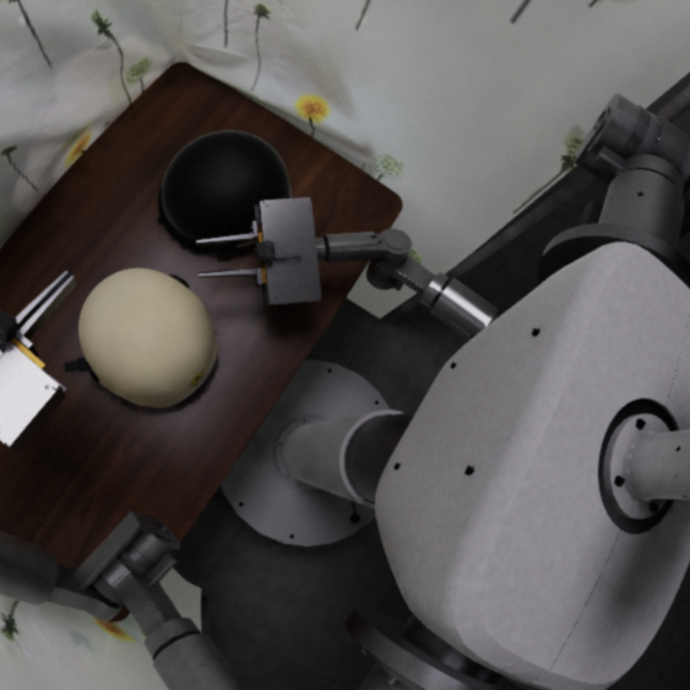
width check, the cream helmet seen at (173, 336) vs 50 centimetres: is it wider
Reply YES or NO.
NO.
